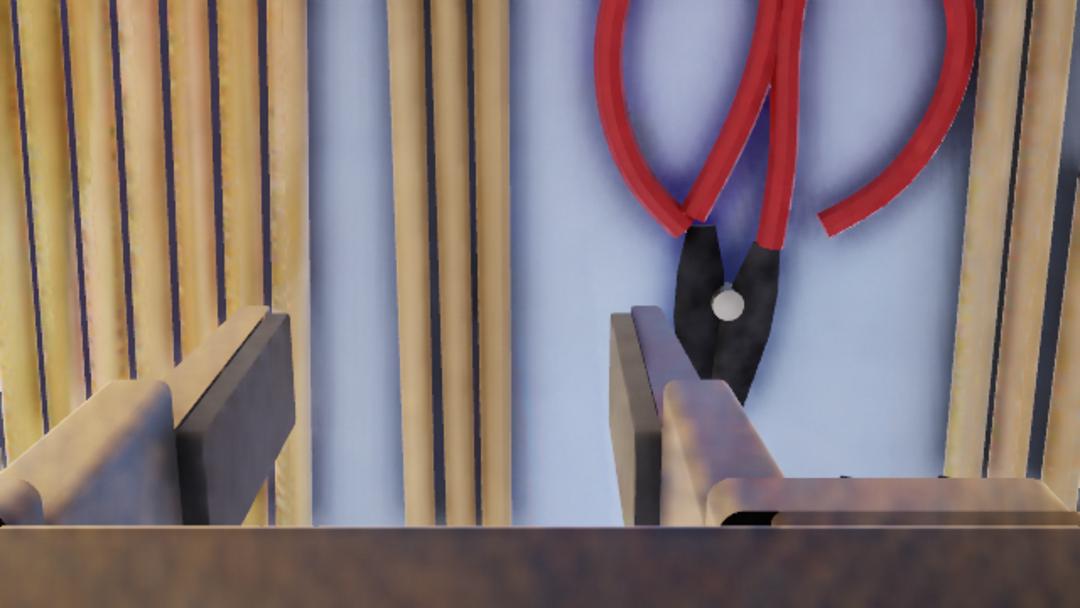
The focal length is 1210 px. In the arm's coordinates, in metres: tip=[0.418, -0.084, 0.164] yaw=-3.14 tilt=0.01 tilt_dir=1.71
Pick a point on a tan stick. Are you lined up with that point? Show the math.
Tan stick: pixel (189, 254)
Going straight down, the gripper lands at: (485, 200)
Gap right in the image ~ -0.073 m
Gap up in the image ~ -0.014 m
Image right, in the arm's axes = (cos(yaw), sin(yaw)) = (cos(-3.14), sin(-3.14)) = (-1.000, -0.002)
Image up, in the arm's axes = (-sin(yaw), cos(yaw)) = (0.002, -1.000)
Move = gap right * image right + gap up * image up = -0.073 * (-1.000, -0.002) + (-0.014) * (0.002, -1.000) = (0.073, 0.014) m
New position = tip + move = (0.418, -0.084) + (0.073, 0.014) = (0.491, -0.070) m
Length of the move = sqrt(0.073**2 + 0.014**2) = 0.074 m
Lined up (within 0.02 m)? 0.074 >= 0.02, so no
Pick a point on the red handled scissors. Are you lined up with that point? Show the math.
Red handled scissors: pixel (736, 313)
Going straight down, the gripper lands at: (485, 200)
Gap right in the image ~ 0.064 m
Gap up in the image ~ -0.028 m
Image right, in the arm's axes = (cos(yaw), sin(yaw)) = (cos(-3.14), sin(-3.14)) = (-1.000, -0.002)
Image up, in the arm's axes = (-sin(yaw), cos(yaw)) = (0.002, -1.000)
Move = gap right * image right + gap up * image up = 0.064 * (-1.000, -0.002) + (-0.028) * (0.002, -1.000) = (-0.064, 0.028) m
New position = tip + move = (0.418, -0.084) + (-0.064, 0.028) = (0.354, -0.056) m
Length of the move = sqrt((-0.064)**2 + 0.028**2) = 0.070 m
Lined up (within 0.02 m)? 0.070 >= 0.02, so no
